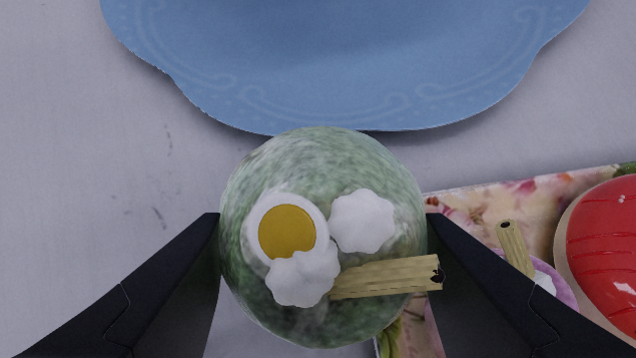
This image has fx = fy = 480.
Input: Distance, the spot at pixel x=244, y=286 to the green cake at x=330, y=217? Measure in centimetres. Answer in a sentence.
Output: From the spot at pixel x=244, y=286 to the green cake at x=330, y=217 it is 2.3 centimetres.
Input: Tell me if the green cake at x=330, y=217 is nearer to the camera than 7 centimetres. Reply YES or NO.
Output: NO.
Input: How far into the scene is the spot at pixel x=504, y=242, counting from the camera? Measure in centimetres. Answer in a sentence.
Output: The distance between the lens and the spot at pixel x=504, y=242 is 15.2 centimetres.
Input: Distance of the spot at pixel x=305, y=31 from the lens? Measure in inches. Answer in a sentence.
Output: The depth of the spot at pixel x=305, y=31 is 10.1 inches.
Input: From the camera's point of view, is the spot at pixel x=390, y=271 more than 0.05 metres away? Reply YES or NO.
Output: YES.
